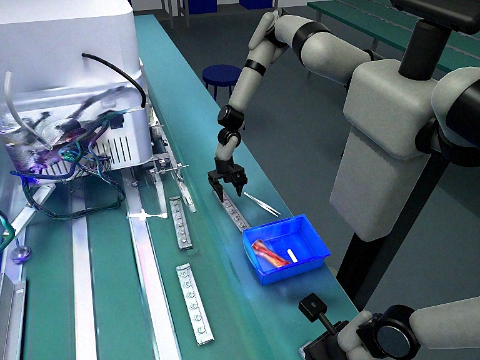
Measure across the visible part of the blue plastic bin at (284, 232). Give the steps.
Physical size ≈ 15.7 cm
Edges: (277, 221), (295, 274)
Size in the image = √((295 - 277)² + (274 - 221)²) = 56 px
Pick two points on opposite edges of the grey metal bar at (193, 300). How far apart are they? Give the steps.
Physical size ≈ 21.7 cm
Edges: (183, 265), (206, 343)
Size in the image = √((206 - 183)² + (343 - 265)²) = 81 px
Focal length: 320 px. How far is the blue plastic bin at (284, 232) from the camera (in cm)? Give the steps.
Depth = focal length · physical size / size in the image = 320 · 15.7 / 56 = 89.7 cm
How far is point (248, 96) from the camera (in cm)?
93.8
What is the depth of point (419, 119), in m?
0.557
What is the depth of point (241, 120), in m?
0.946
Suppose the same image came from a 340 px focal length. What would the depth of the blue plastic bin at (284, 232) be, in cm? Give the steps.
Depth = focal length · physical size / size in the image = 340 · 15.7 / 56 = 95.3 cm
